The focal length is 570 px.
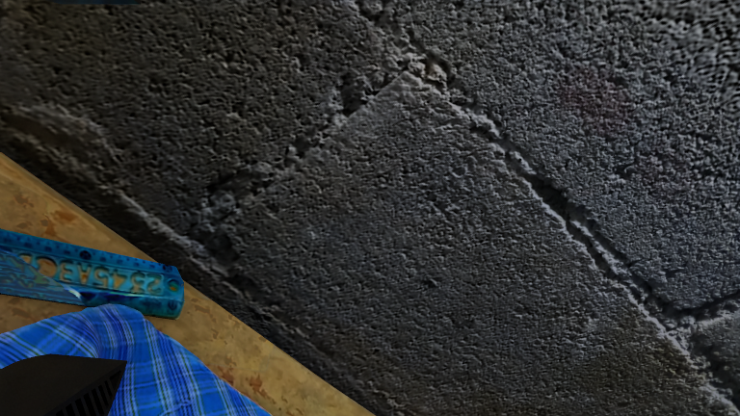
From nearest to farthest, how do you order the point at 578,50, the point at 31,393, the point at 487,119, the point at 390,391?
the point at 31,393
the point at 578,50
the point at 487,119
the point at 390,391

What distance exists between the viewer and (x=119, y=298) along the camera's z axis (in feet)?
1.135

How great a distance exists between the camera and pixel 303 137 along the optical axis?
32.8 centimetres

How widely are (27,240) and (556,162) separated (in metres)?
0.300

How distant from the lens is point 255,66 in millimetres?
305

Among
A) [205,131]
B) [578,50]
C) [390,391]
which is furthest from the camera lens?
[390,391]

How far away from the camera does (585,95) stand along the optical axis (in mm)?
290

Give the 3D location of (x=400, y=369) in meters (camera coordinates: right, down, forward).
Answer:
(0.023, 0.122, 0.432)

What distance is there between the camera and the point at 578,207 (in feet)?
1.080

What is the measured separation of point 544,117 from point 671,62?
0.063m

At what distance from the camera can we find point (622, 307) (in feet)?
1.207

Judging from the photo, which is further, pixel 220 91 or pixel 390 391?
pixel 390 391

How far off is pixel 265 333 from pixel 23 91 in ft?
0.740

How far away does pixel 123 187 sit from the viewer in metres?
0.366

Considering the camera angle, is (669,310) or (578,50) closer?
(578,50)

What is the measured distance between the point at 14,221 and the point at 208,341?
136mm

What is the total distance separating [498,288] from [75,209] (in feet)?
0.902

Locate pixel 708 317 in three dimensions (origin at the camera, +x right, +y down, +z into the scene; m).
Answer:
(0.217, 0.070, 0.367)

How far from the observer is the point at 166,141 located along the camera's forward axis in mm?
340

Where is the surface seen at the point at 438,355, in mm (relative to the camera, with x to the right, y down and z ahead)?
(50, 108, 418)

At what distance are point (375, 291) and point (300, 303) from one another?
57mm

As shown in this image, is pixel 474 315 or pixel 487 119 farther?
pixel 474 315

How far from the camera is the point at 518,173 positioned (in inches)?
12.66
